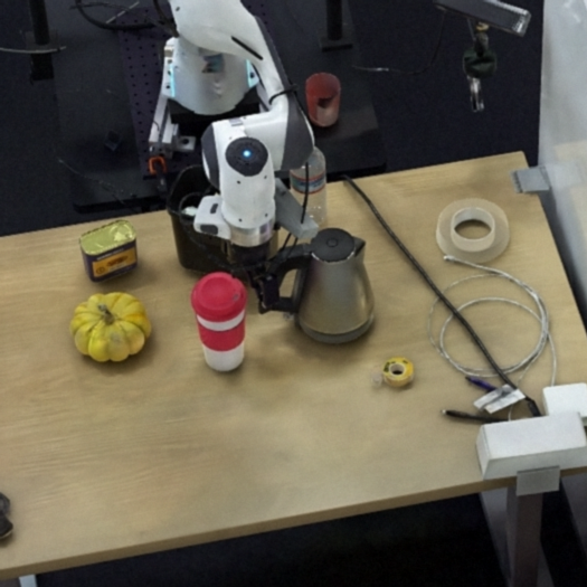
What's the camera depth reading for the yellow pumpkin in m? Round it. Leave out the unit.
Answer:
4.5
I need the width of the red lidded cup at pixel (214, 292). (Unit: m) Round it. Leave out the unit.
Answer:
0.1
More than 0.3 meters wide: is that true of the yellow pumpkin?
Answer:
no
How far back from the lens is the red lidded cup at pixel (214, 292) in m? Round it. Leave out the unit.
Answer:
4.4
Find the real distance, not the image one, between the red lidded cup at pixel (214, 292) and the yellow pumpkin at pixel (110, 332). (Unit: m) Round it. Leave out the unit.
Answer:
0.2
